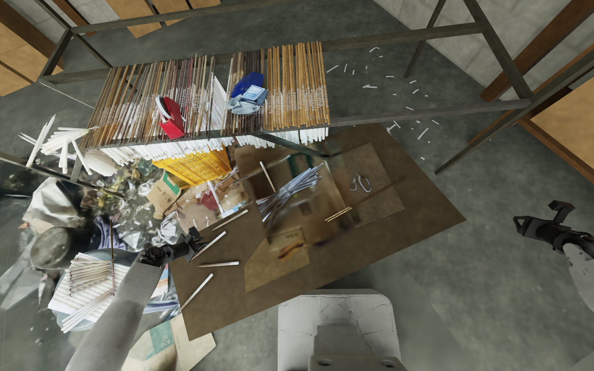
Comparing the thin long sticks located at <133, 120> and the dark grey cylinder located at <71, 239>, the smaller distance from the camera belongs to the thin long sticks.
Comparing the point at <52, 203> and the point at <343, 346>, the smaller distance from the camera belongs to the point at <343, 346>.
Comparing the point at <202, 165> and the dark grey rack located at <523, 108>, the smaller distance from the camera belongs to the dark grey rack located at <523, 108>.
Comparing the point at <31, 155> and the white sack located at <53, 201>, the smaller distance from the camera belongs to the point at <31, 155>.
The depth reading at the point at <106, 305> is 32.2 inches.
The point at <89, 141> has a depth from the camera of 33.2 inches.
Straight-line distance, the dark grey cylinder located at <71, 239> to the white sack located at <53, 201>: 15.7 inches.
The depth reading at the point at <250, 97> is 32.6 inches.
